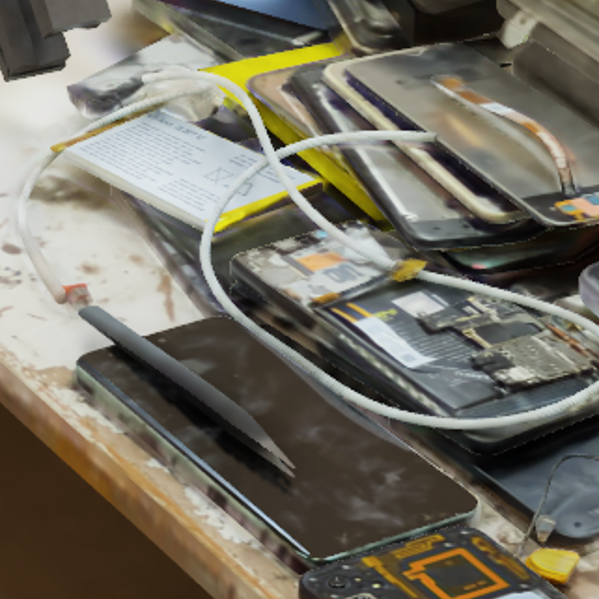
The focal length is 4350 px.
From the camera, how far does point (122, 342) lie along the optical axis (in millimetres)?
1546

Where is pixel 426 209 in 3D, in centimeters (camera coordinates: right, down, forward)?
(4.7, -3.3, 160.7)

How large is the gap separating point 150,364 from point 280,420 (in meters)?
0.06

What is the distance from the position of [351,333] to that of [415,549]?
127mm

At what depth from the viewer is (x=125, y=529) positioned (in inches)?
70.07

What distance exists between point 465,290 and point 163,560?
24.0cm

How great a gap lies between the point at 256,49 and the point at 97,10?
0.872 feet

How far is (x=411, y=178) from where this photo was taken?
5.342 ft

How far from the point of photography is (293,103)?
1681 mm

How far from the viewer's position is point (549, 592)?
4.676 feet

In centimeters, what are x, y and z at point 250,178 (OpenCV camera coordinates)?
(-1.8, -4.5, 162.2)

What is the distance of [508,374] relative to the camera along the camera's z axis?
1527 mm

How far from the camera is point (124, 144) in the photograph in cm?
166.8

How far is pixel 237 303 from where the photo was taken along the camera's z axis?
158.6 centimetres
